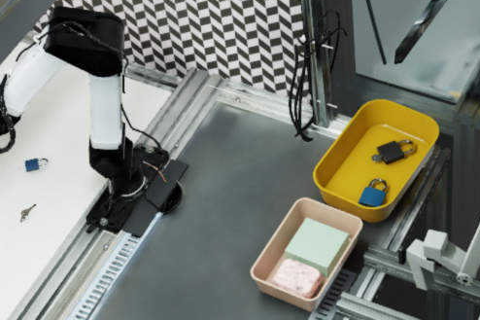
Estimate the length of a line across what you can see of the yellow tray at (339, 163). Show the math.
Physical span ≈ 16.1 cm
Opposite edges: (341, 133), (410, 182)
Span in the image = √((410 - 341)² + (182 - 133)²) = 85 px
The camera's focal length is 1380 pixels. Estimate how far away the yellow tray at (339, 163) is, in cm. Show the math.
Distance from the camera = focal length · physical span / span in the image = 1380 · 16.1 / 85 = 261.4 cm
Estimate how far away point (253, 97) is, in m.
2.683
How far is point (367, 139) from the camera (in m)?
2.587
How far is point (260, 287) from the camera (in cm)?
235.0
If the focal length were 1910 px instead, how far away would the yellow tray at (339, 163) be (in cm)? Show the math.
Distance from the camera = focal length · physical span / span in the image = 1910 · 16.1 / 85 = 361.8 cm
